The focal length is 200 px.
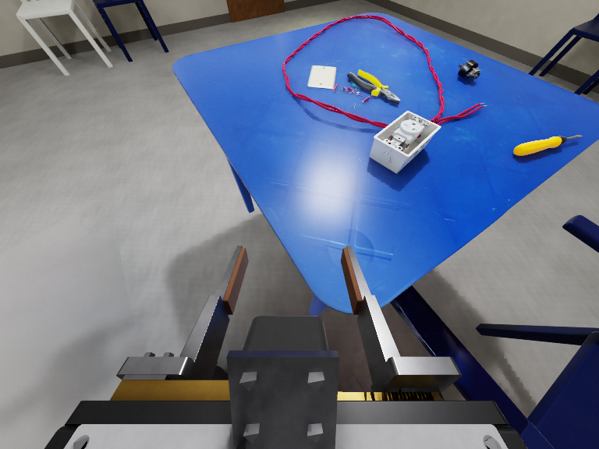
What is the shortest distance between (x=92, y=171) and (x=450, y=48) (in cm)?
206.0

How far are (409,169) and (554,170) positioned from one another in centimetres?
26.8

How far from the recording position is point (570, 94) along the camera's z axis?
19.14 inches

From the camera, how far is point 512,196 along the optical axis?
0.330 m

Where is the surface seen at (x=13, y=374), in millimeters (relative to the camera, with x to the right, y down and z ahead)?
(-1181, 620, 808)

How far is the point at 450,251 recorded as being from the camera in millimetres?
281

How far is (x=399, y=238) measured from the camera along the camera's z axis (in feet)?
0.953

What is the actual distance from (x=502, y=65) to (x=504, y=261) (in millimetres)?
974

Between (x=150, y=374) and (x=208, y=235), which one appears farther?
(x=208, y=235)

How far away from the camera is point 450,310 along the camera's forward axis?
0.935 m

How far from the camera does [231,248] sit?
108.5cm

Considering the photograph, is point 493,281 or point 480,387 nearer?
point 480,387

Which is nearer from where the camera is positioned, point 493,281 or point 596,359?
point 596,359

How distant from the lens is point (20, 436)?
2.357ft

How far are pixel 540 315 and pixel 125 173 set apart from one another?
2.510 metres

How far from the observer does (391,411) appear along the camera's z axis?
0.063 meters

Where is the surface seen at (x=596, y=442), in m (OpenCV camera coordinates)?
(0.628, 0.462, 0.414)
